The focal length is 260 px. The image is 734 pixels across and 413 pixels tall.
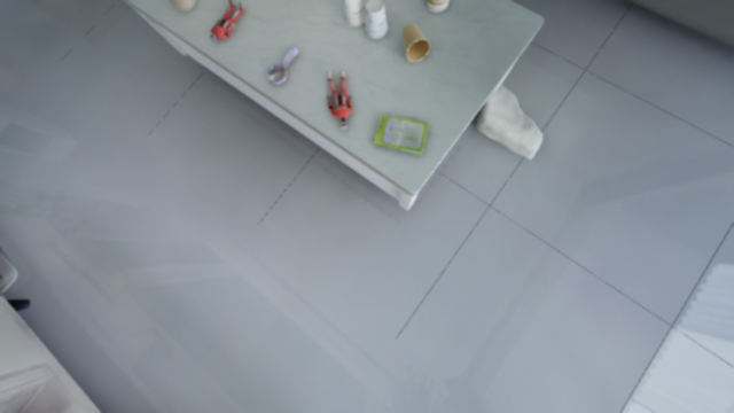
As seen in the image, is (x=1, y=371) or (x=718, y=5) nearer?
(x=1, y=371)

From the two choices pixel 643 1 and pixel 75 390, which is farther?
pixel 643 1

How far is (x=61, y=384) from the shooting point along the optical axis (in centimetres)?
104.6

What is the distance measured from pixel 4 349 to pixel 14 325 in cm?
13.2

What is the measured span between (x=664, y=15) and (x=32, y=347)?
3.038 m

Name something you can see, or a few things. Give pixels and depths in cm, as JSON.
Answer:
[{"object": "green box", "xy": [408, 134], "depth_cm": 73.5}, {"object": "white cup", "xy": [373, 28], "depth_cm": 78.9}]

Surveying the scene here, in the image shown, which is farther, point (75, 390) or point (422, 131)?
point (75, 390)

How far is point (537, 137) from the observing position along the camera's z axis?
1113mm

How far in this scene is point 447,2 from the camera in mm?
807

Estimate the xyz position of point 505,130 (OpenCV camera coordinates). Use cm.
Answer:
(58.7, -32.4, 109.3)

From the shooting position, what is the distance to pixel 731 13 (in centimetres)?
100.9

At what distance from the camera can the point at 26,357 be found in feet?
3.349

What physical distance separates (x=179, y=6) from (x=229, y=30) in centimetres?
22.0

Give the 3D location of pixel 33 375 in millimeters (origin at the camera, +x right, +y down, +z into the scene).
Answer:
(-1304, 662, 1008)

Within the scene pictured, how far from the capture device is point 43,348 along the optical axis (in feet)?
3.625

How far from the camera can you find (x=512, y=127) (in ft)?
3.561

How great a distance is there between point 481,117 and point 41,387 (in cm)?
213.5

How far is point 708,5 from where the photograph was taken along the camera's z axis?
1.028 m
